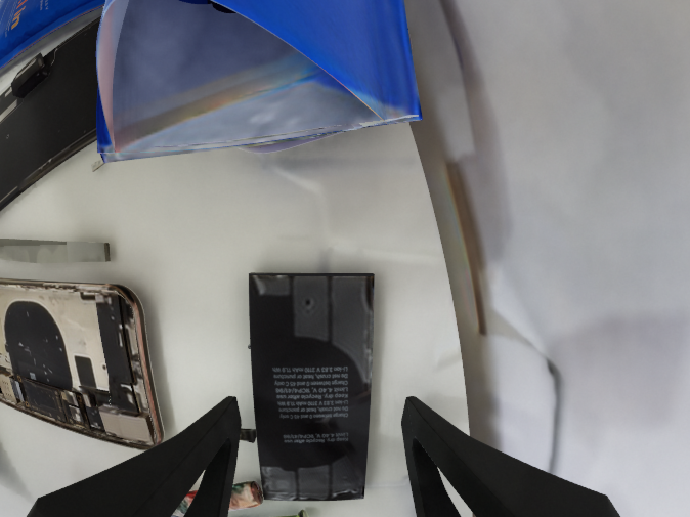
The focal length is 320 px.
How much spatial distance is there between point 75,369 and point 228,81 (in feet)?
0.455

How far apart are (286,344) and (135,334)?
0.058 m

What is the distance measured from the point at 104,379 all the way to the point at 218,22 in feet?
0.462

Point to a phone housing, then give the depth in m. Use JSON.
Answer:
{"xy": [65, 329], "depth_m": 0.101}

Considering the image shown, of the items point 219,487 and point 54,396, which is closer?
point 219,487

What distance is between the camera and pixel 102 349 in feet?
0.338

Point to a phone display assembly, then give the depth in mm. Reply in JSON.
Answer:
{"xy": [25, 147], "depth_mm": 93}

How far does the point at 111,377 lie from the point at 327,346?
93 mm

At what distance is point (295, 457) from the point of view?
0.108 meters

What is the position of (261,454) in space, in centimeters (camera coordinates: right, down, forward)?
(-3.2, 7.8, 10.7)

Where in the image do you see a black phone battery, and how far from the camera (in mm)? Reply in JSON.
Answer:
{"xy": [307, 347], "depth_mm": 107}

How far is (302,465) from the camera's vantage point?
109mm

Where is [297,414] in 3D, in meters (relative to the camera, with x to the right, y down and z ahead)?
(-0.017, 0.057, 0.108)

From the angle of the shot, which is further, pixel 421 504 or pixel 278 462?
pixel 278 462

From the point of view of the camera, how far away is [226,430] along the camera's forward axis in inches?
3.27

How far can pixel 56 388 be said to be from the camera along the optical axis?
9.9 cm

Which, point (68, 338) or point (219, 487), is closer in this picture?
point (219, 487)

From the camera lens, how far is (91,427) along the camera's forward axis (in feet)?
0.338

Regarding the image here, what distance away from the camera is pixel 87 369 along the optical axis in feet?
0.336

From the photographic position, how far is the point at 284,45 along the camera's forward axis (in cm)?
6.1
